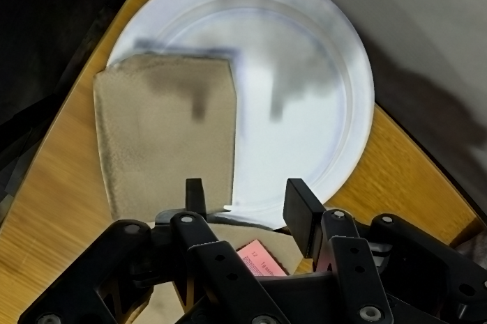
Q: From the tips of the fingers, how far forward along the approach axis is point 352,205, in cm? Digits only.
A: 7.8
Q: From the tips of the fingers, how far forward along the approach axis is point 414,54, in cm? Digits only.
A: 26.9
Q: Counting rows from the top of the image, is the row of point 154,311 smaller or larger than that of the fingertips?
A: larger
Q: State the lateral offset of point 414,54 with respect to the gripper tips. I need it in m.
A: right 0.283
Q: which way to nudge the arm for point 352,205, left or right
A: right
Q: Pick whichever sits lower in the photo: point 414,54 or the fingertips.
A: the fingertips
